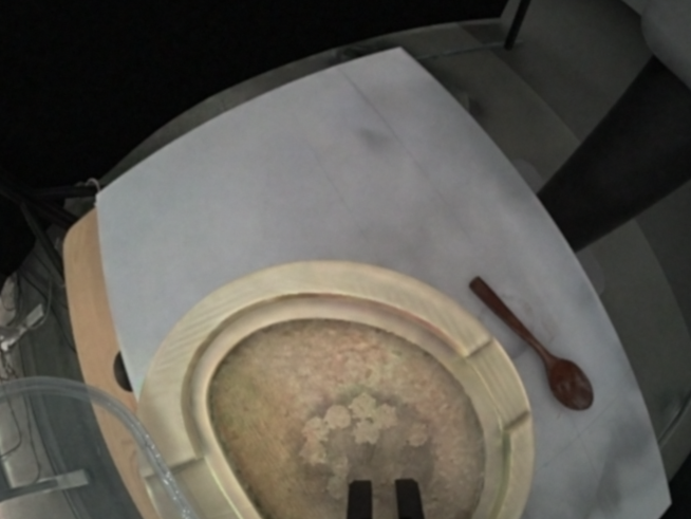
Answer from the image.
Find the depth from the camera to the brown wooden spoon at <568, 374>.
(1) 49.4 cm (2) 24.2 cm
(2) 24.2 cm
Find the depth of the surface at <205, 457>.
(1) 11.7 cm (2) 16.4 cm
(1) 11.7 cm
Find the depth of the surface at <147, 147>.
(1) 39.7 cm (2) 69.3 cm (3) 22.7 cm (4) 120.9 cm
(4) 120.9 cm
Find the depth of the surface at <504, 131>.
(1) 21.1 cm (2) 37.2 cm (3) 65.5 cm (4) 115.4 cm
(4) 115.4 cm
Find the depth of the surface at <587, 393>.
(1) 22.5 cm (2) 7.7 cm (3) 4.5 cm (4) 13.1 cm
(1) 22.5 cm
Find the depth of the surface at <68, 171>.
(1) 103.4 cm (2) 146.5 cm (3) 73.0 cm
(1) 103.4 cm
